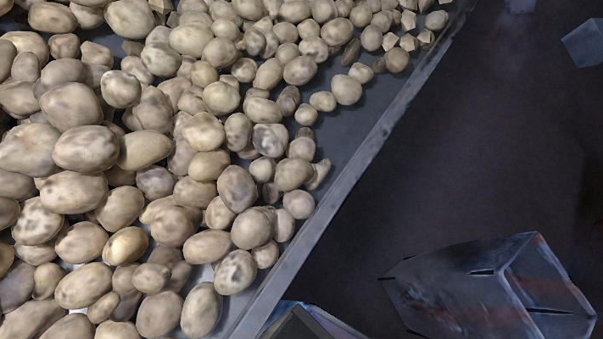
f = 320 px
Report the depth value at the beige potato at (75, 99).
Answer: 369 millimeters
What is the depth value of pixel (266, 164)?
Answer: 444 millimeters
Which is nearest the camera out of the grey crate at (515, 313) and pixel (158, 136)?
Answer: pixel (158, 136)
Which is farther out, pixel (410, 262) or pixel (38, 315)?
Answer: pixel (410, 262)
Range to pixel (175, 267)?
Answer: 414 millimeters
